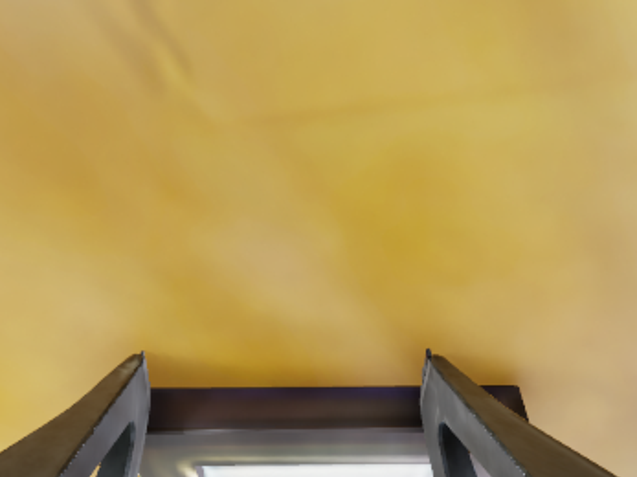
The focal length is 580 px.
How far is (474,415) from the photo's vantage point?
123 millimetres

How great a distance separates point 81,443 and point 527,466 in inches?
3.16

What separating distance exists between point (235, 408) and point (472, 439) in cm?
6.5

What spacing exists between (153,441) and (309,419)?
0.141 ft

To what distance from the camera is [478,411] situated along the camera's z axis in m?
0.12

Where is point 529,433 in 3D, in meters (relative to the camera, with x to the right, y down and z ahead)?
(0.040, 0.039, 0.115)

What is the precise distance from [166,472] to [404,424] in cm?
7.0

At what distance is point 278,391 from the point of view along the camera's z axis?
0.533 ft

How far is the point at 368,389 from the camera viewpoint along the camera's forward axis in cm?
16.5

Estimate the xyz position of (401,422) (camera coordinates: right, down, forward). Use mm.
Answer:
(22, 51, 158)

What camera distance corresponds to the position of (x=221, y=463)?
6.37 inches

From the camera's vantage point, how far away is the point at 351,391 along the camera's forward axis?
164 millimetres

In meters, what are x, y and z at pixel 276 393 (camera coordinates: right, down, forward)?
(-0.012, 0.045, 0.162)

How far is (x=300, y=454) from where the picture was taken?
161 millimetres

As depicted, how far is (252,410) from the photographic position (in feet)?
0.52

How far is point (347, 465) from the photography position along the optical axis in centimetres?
17.1

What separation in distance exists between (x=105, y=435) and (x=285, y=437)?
54 mm
